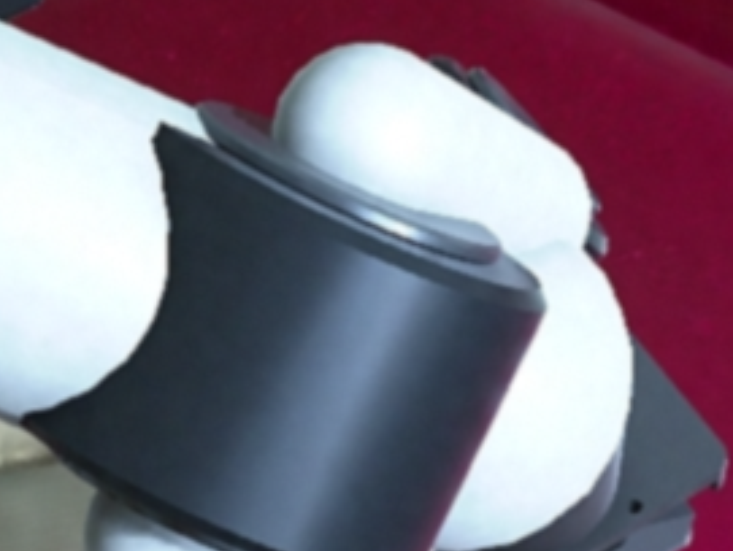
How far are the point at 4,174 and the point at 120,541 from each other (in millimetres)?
78

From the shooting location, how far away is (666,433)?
1.395 metres

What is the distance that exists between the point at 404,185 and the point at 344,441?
51mm

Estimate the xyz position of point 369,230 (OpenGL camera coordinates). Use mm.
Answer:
(0, 8, -924)

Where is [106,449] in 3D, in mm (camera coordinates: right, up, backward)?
(-47, -31, -926)

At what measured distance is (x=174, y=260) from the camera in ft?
3.030

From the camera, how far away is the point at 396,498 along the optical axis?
3.070ft

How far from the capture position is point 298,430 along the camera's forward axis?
36.29 inches

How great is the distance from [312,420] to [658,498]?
0.473m

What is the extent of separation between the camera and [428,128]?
944 mm

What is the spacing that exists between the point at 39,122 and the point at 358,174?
0.060 m

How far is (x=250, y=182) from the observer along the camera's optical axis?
3.020 feet

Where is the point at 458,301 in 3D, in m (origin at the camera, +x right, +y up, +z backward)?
(0.017, -0.005, -0.925)

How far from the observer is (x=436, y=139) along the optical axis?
0.945m

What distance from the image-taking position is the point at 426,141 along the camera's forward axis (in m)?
0.943

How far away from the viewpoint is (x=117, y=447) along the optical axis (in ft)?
3.037
